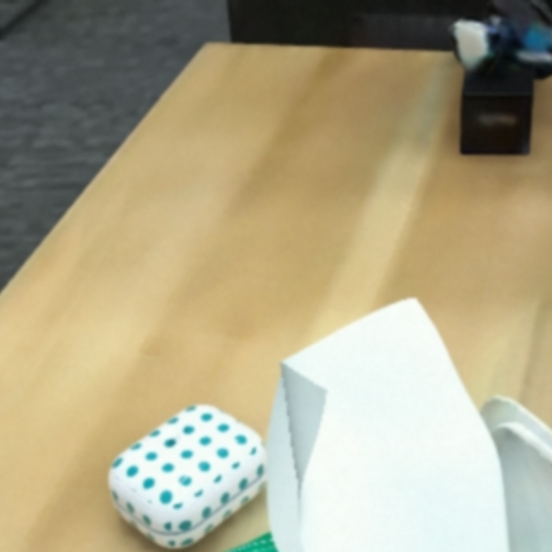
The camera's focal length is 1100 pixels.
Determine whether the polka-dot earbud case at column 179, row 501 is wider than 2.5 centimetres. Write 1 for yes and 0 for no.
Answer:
1
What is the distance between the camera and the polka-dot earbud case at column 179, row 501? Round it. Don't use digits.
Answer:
forty-three centimetres
